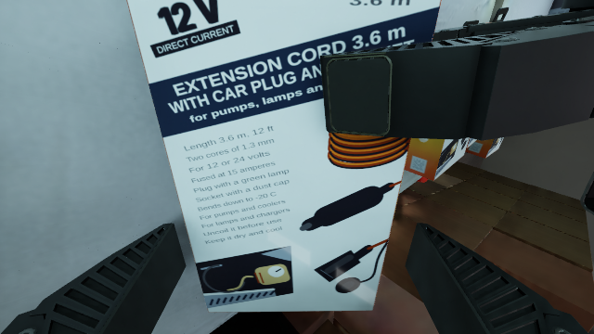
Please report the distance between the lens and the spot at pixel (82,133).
Approximately 118 mm.
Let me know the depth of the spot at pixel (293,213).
Approximately 118 mm.
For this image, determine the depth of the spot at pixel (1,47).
Approximately 94 mm.
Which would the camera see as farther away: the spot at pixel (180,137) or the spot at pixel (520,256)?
The spot at pixel (520,256).
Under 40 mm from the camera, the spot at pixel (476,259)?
No.
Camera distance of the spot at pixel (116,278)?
Approximately 89 mm.
